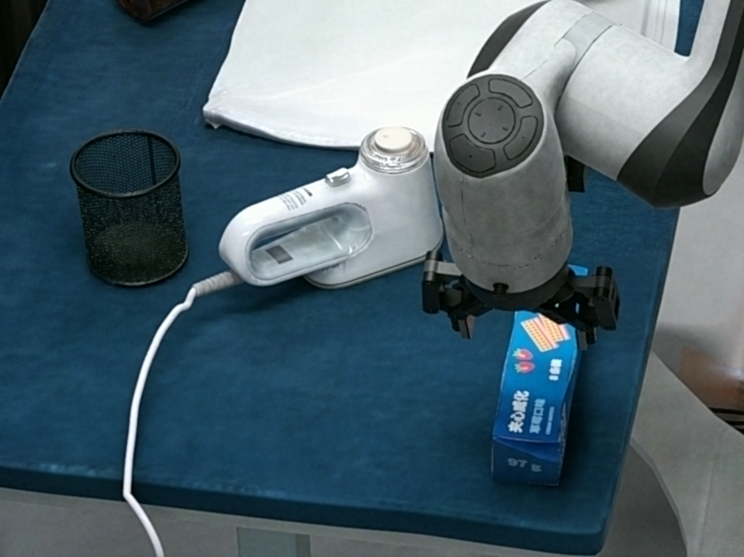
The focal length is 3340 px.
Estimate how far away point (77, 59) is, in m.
2.97
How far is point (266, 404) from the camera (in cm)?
261.2
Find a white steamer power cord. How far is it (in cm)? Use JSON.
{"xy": [133, 503], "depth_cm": 252.8}
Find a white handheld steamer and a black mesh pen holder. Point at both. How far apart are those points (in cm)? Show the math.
White handheld steamer: at (339, 239), depth ≈ 271.4 cm
Black mesh pen holder: at (127, 263), depth ≈ 270.9 cm
Difference in the image plane ≈ 17.3 cm
Depth difference = 271.4 - 270.9 = 0.5 cm
Total distance = √(difference in the image plane² + depth difference²) = √(17.3² + 0.5²) = 17.3 cm
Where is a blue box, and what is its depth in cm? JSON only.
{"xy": [525, 377], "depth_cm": 256.5}
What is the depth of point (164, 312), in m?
2.70
